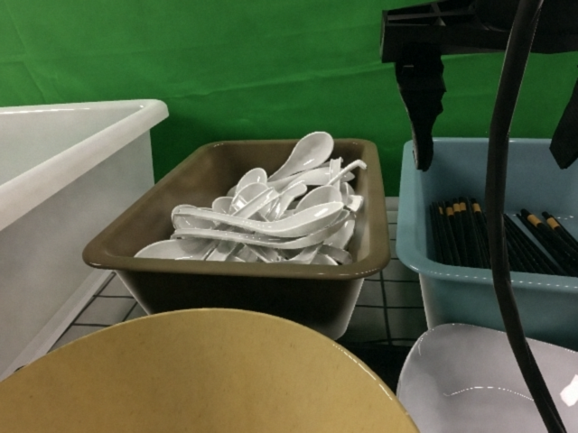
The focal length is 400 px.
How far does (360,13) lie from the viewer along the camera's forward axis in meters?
0.46

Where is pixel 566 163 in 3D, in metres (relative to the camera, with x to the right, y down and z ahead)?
(0.166, -0.032, 0.237)

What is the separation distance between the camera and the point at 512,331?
0.341 feet

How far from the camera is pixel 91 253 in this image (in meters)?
0.29

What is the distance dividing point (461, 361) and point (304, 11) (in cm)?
40.6

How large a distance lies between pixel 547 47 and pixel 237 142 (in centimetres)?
39.6

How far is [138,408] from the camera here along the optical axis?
22.1 cm

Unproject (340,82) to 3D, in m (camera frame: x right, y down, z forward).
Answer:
(0.065, -0.168, 0.497)

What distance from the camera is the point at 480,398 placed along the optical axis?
254mm

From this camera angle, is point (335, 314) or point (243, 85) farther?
point (243, 85)

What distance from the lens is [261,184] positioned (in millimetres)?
420

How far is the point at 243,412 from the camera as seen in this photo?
22.0cm

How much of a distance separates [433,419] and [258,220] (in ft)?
0.70

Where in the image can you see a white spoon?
(287, 226)

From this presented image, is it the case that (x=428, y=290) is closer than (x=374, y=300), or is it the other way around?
(x=428, y=290)

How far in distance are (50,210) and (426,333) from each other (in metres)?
0.30

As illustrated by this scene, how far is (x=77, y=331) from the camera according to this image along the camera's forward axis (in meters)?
0.35
